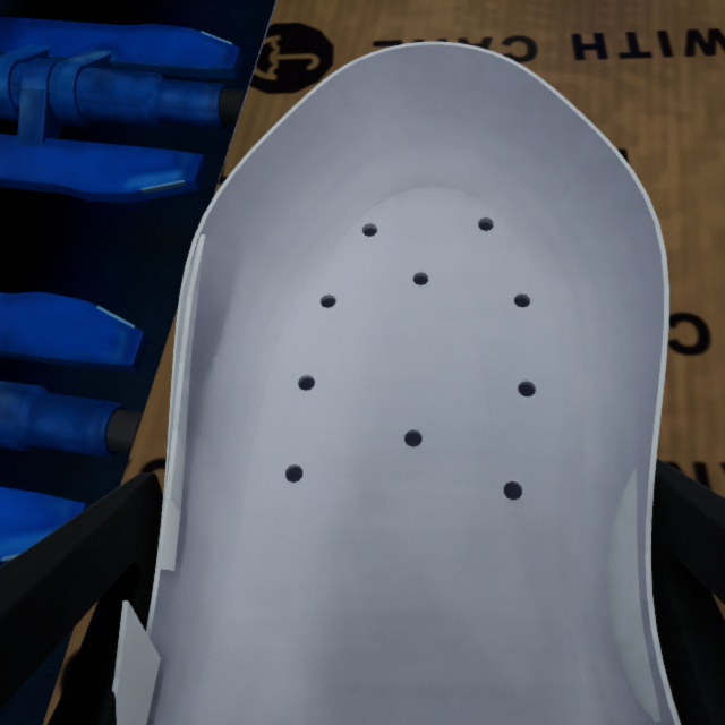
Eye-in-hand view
From where the picture was taken, the white shoe sole located at (460, 446) is about 12.1 cm away.
When the spot at pixel (571, 53) and the spot at pixel (160, 585) are compared by camera distance, the farther is the spot at pixel (571, 53).
The picture puts the spot at pixel (378, 547) at a depth of 11.6 cm.
Between the spot at pixel (443, 554) and the spot at pixel (82, 316), the one closer to the camera is the spot at pixel (443, 554).
From the viewpoint of this photo, the spot at pixel (213, 404) is 12.2 cm away.
The spot at pixel (264, 654) has a depth from the camera of 11.2 cm.
